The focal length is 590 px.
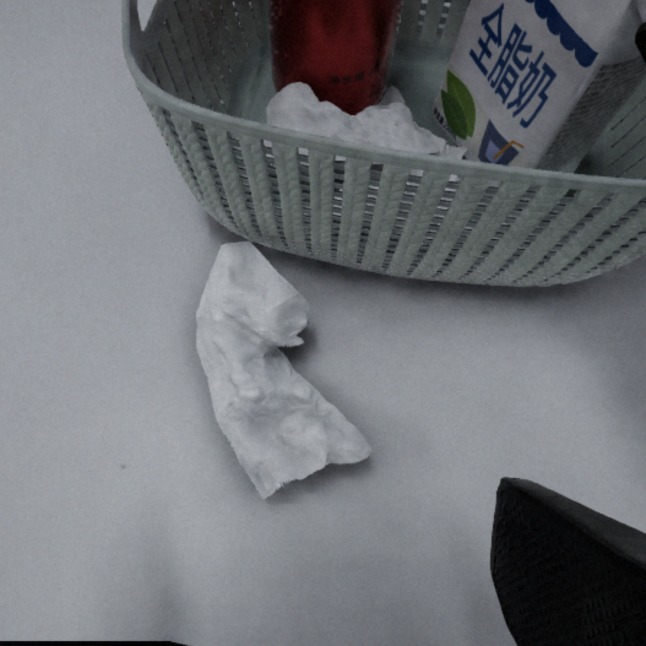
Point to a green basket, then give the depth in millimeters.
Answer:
[620, 218], 191 millimeters

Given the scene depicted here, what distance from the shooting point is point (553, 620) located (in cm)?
9.1

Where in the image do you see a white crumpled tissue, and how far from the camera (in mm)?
(247, 401), 223 mm

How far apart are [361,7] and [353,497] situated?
186mm

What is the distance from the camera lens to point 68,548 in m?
0.21

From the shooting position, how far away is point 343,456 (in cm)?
20.8

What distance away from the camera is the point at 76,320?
0.25 meters

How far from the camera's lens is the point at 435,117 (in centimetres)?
29.2

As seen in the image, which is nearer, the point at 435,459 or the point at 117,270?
the point at 435,459

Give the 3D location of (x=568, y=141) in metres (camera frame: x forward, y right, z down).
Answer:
(0.239, 0.096, -0.071)

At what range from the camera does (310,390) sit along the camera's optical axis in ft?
0.75

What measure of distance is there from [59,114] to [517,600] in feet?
0.96

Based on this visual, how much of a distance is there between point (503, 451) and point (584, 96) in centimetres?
13.4

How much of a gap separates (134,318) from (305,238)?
82 millimetres

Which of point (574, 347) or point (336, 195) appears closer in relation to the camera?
point (336, 195)

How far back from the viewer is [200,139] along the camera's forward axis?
0.621ft

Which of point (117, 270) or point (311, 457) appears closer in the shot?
point (311, 457)

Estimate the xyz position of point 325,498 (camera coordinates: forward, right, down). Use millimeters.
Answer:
(224, 1, 68)

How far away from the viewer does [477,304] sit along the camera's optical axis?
0.853 feet
